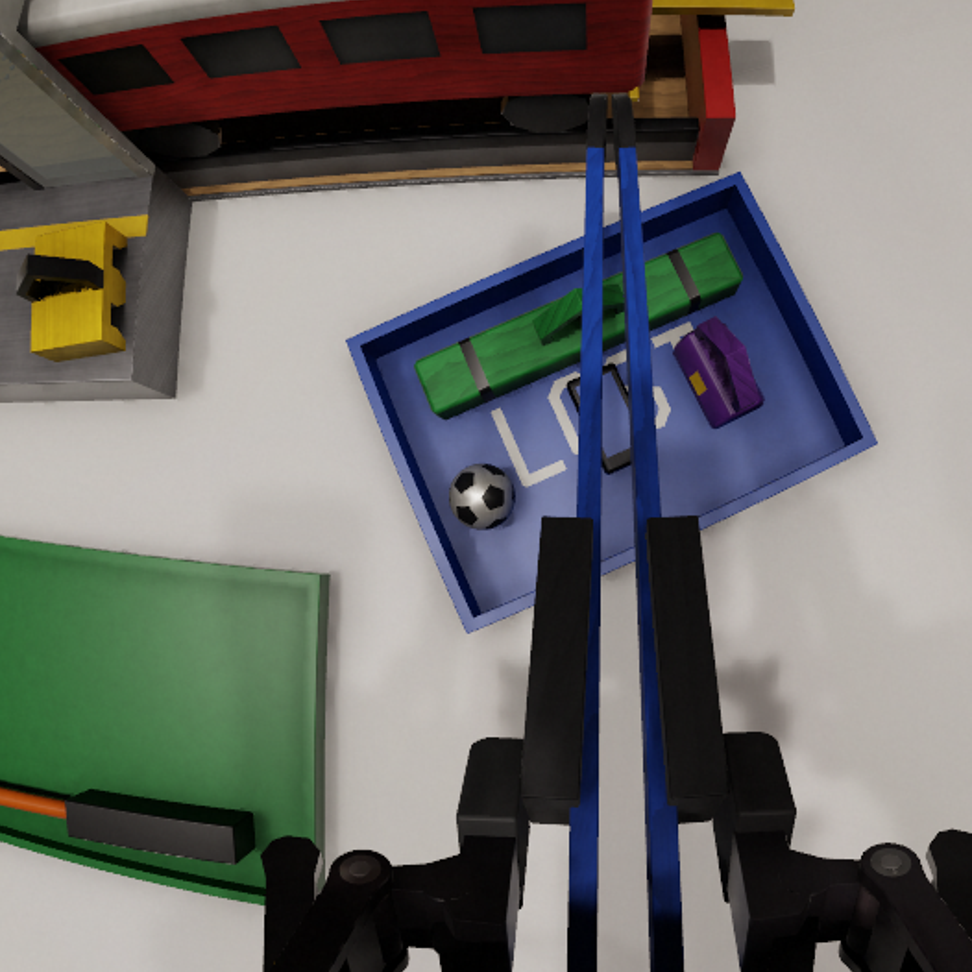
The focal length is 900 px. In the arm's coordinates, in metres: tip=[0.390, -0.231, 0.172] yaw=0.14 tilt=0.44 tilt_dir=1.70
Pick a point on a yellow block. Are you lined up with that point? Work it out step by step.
Yellow block: at (61, 274)
Going straight down, the gripper lands at: (605, 657)
Offset right in the image ≈ -0.173 m
Offset up in the image ≈ 0.117 m
Image right, in the arm's axes = (cos(yaw), sin(yaw)) = (cos(0.14), sin(0.14)) = (0.990, 0.140)
Image up, in the arm's axes = (-sin(yaw), cos(yaw)) = (-0.140, 0.990)
Move = offset right * image right + offset up * image up = -0.173 * (0.990, 0.140) + 0.117 * (-0.140, 0.990) = (-0.188, 0.092) m
Target = tip + move = (0.390, -0.231) + (-0.188, 0.092) = (0.202, -0.139) m
Length of the move = sqrt((-0.188)^2 + 0.092^2) = 0.209 m
Lined up (within 0.02 m)? 0.209 >= 0.02, so no
